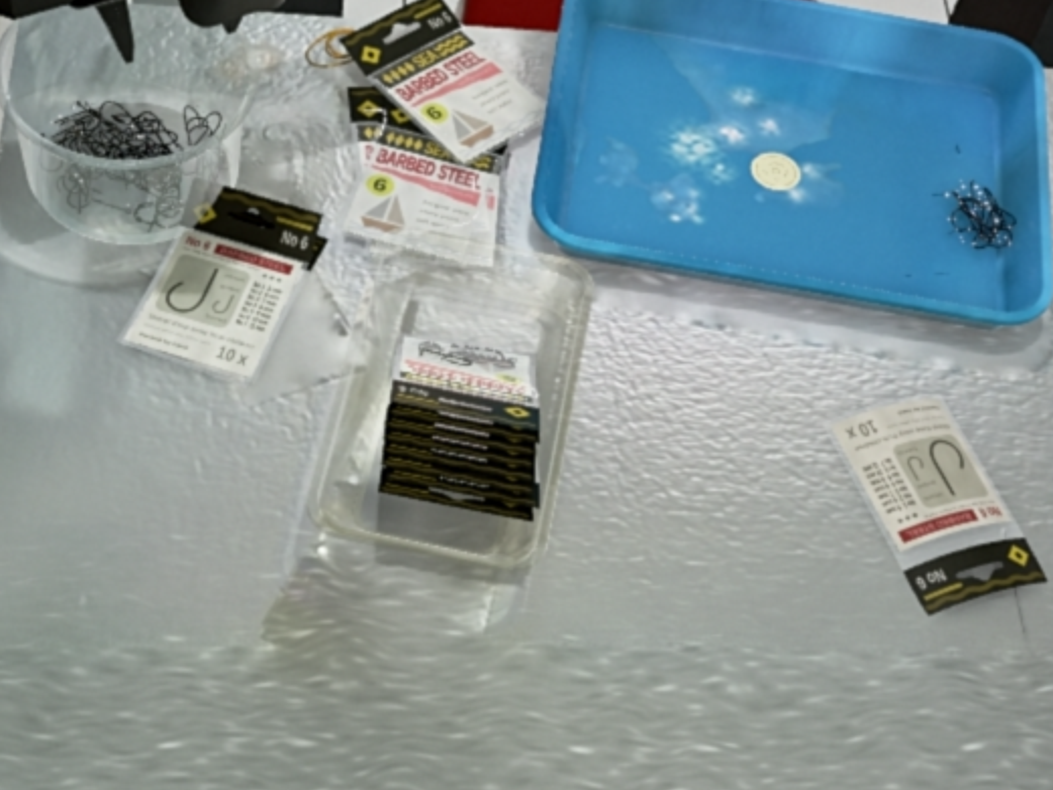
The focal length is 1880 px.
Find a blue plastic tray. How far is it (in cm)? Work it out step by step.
Pixel: (775, 148)
Endpoints: (545, 103), (1050, 192)
Apparent span = √((1050 − 545)² + (192 − 103)²) = 513 px
True span ≈ 27.6 cm
Distance from the camera = focal length × true span ÷ apparent span = 1880 × 27.6 ÷ 513 = 101.1 cm
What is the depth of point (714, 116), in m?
1.055
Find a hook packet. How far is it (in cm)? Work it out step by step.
Pixel: (182, 316)
Endpoints: (166, 254), (288, 308)
Apparent span = √((288 − 166)² + (308 − 254)²) = 133 px
True span ≈ 7.0 cm
Distance from the camera = focal length × true span ÷ apparent span = 1880 × 7.0 ÷ 133 = 98.9 cm
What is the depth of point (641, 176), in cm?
102.5
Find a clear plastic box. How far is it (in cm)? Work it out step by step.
Pixel: (338, 491)
Endpoints: (339, 375), (569, 422)
Apparent span = √((569 − 339)² + (422 − 375)²) = 235 px
True span ≈ 11.2 cm
Distance from the camera = focal length × true span ÷ apparent span = 1880 × 11.2 ÷ 235 = 89.6 cm
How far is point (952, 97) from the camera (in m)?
1.082
